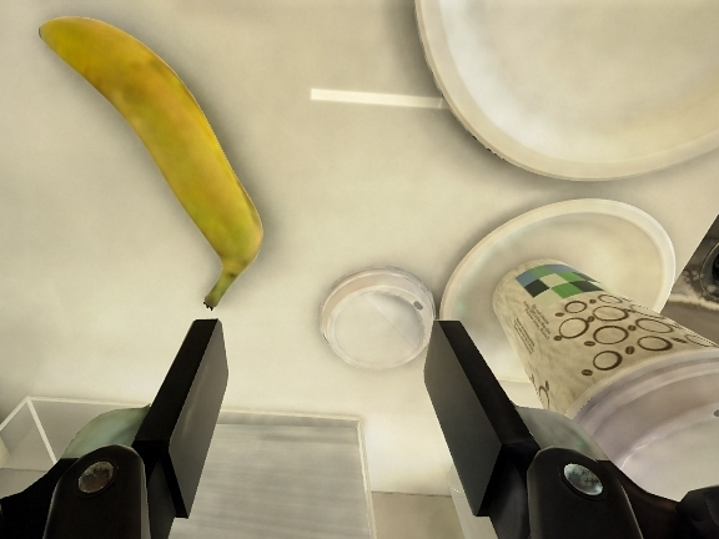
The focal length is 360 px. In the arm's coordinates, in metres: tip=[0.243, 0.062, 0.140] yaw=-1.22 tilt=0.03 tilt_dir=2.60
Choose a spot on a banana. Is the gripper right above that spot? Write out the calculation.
Banana: at (227, 213)
Going straight down, the gripper lands at: (322, 190)
Gap right in the image: about -0.054 m
Gap up in the image: about -0.004 m
Image right, in the arm's axes = (cos(yaw), sin(yaw)) = (cos(-1.22), sin(-1.22)) = (0.344, -0.939)
Image up, in the arm's axes = (-sin(yaw), cos(yaw)) = (0.939, 0.344)
Move = gap right * image right + gap up * image up = -0.054 * (0.344, -0.939) + (-0.004) * (0.939, 0.344) = (-0.022, 0.049) m
Goal = tip + move = (0.243, 0.062) + (-0.022, 0.049) = (0.221, 0.111) m
Length of the move = sqrt((-0.022)^2 + 0.049^2) = 0.054 m
Lined up (within 0.02 m)? 0.054 >= 0.02, so no
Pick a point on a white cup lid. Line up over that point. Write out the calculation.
White cup lid: at (403, 311)
Going straight down, the gripper lands at: (322, 190)
Gap right in the image: about 0.059 m
Gap up in the image: about -0.082 m
Image right, in the arm's axes = (cos(yaw), sin(yaw)) = (cos(-1.22), sin(-1.22)) = (0.344, -0.939)
Image up, in the arm's axes = (-sin(yaw), cos(yaw)) = (0.939, 0.344)
Move = gap right * image right + gap up * image up = 0.059 * (0.344, -0.939) + (-0.082) * (0.939, 0.344) = (-0.057, -0.084) m
Goal = tip + move = (0.243, 0.062) + (-0.057, -0.084) = (0.186, -0.022) m
Length of the move = sqrt((-0.057)^2 + (-0.084)^2) = 0.102 m
Already lined up (within 0.02 m)? 0.102 >= 0.02, so no
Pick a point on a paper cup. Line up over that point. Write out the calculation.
Paper cup: at (567, 348)
Going straight down, the gripper lands at: (322, 190)
Gap right in the image: about 0.121 m
Gap up in the image: about -0.054 m
Image right, in the arm's axes = (cos(yaw), sin(yaw)) = (cos(-1.22), sin(-1.22)) = (0.344, -0.939)
Image up, in the arm's axes = (-sin(yaw), cos(yaw)) = (0.939, 0.344)
Move = gap right * image right + gap up * image up = 0.121 * (0.344, -0.939) + (-0.054) * (0.939, 0.344) = (-0.009, -0.132) m
Goal = tip + move = (0.243, 0.062) + (-0.009, -0.132) = (0.234, -0.070) m
Length of the move = sqrt((-0.009)^2 + (-0.132)^2) = 0.132 m
Already lined up (within 0.02 m)? 0.132 >= 0.02, so no
